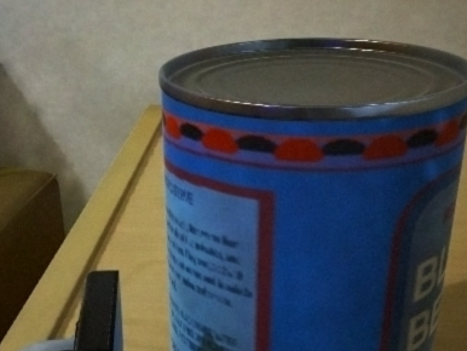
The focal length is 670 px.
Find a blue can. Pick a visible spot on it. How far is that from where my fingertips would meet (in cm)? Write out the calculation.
Where the fingertips would meet: at (296, 274), depth ≈ 16.7 cm
Blue can: at (312, 312), depth ≈ 15.2 cm
Ahead = object depth − fingertip depth = 15.2 − 16.7 = -1.5 cm
Right of the fingertips ≈ 0.0 cm
Down from the fingertips ≈ 0.7 cm
Distance = √(ahead² + right² + down²) = √((-1.5)² + 0.0² + 0.7²) = 1.7 cm
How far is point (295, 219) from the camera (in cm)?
14.4
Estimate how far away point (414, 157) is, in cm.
14.0
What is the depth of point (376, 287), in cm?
15.0
